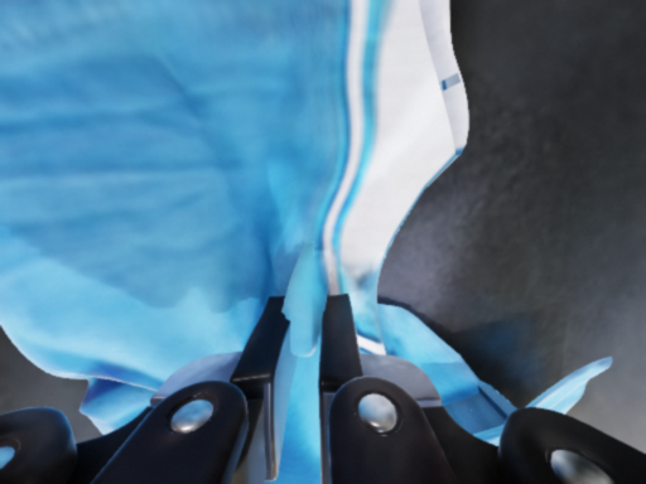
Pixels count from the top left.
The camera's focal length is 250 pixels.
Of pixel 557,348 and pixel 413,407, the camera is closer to pixel 413,407.
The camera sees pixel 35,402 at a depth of 106 millimeters.
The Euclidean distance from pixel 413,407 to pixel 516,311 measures 128 millimeters.
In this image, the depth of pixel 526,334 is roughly 129 millimeters.
